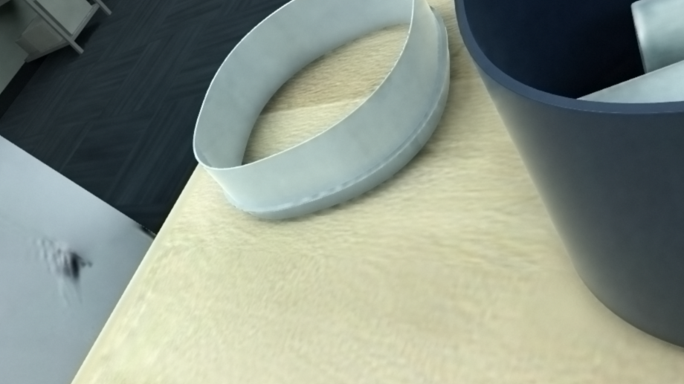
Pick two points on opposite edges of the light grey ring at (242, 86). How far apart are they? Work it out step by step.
Actual size ~ 13.1 cm
Opposite edges: (212, 177), (441, 18)
Apparent size = sqrt((441 - 212)**2 + (177 - 18)**2) = 279 px
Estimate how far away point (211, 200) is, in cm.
33.3
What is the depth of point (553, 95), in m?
0.101
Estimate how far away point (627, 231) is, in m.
0.120
